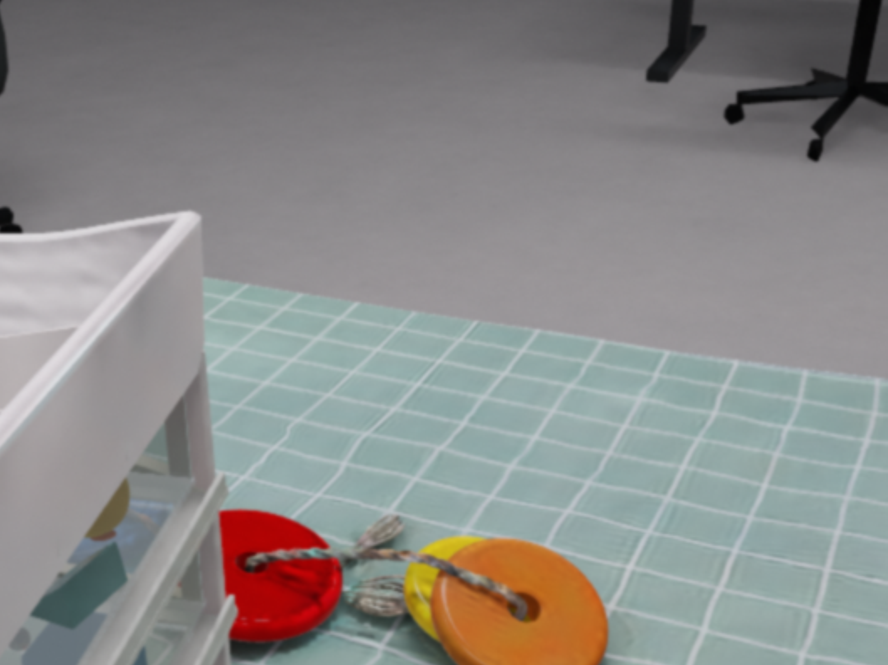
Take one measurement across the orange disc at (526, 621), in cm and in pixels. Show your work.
Physical size ≈ 8.7 cm
Edges: (436, 576), (602, 659)
Size in the image = √((602 - 436)² + (659 - 576)²) = 186 px
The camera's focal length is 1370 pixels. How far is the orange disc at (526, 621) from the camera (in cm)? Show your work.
Depth = focal length × physical size / size in the image = 1370 × 8.7 / 186 = 64.1 cm
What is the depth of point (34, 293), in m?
0.523
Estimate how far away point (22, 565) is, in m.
0.380
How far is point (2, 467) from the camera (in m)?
0.357
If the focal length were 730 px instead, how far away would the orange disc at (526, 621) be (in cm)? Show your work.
Depth = focal length × physical size / size in the image = 730 × 8.7 / 186 = 34.1 cm
